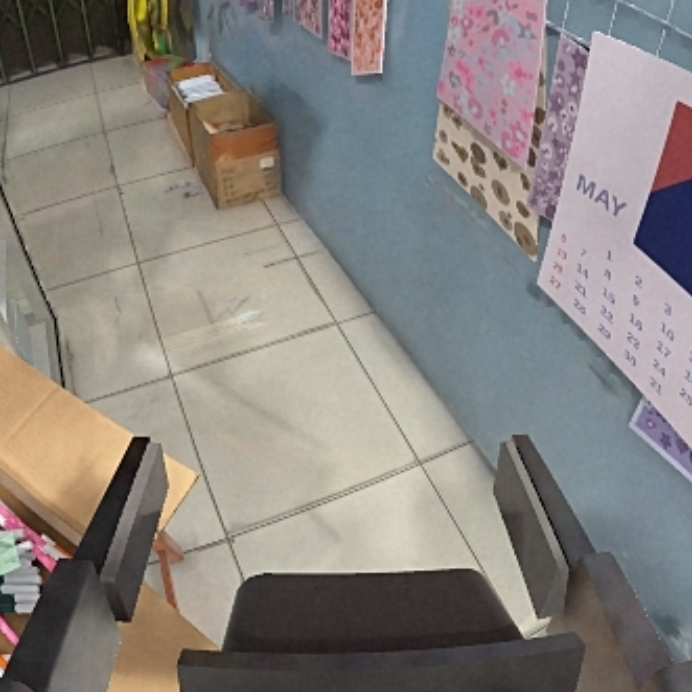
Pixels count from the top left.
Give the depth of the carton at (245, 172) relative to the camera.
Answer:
Approximately 1.568 m.
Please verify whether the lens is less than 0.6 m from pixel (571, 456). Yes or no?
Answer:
no
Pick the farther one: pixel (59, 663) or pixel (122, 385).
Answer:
Pixel (122, 385), I'd say.
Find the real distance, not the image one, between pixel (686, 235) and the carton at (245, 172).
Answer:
Just about 1.285 m.
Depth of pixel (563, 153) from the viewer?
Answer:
0.658 m from the camera.
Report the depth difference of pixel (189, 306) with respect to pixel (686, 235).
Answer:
by 0.852 m
